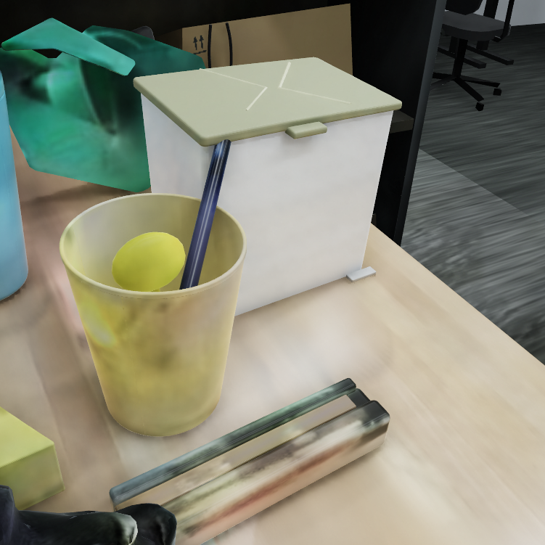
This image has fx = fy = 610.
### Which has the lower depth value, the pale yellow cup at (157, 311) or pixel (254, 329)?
the pale yellow cup at (157, 311)

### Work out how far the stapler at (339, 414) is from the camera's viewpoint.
approximately 14.3 inches

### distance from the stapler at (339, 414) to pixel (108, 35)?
approximately 14.1 inches

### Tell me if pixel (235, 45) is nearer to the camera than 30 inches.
no

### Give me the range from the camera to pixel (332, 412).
approximately 14.3 inches

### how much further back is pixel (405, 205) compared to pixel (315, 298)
approximately 43.2 inches

